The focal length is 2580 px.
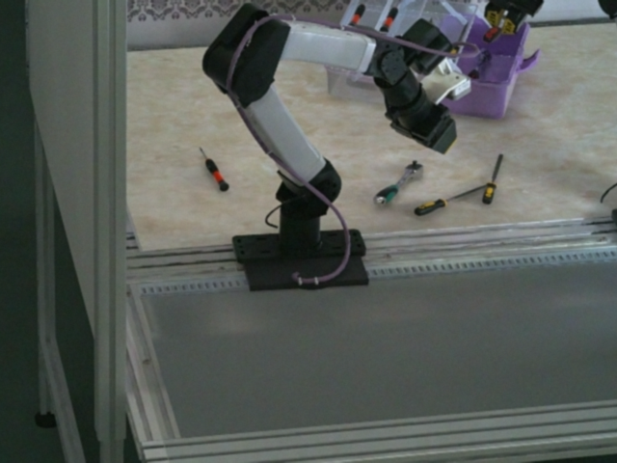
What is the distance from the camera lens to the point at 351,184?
13.637 feet

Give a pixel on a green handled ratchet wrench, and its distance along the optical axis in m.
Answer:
[382,195], 4.088 m

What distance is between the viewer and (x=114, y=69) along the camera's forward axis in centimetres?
336.8

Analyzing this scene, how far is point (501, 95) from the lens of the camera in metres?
4.350

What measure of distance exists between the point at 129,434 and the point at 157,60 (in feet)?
2.564

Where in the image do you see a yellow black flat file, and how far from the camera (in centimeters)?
(491, 188), 413.4 centimeters

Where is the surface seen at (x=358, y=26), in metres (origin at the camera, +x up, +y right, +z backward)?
(0.306, 0.074, -3.852)

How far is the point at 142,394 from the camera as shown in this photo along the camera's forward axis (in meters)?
3.602

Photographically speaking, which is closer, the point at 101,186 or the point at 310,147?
the point at 101,186

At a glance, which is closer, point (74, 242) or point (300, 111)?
point (74, 242)

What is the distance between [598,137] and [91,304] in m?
0.968

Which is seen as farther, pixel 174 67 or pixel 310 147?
pixel 174 67

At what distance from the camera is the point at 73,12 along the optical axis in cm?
383.2

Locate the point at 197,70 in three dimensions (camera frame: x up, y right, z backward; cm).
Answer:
(28.0, -19.4, -449.8)

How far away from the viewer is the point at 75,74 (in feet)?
12.668

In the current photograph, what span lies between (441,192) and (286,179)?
362mm

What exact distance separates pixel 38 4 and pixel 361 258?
79.2 centimetres

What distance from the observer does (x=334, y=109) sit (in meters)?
4.388

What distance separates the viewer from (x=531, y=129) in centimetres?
434.9
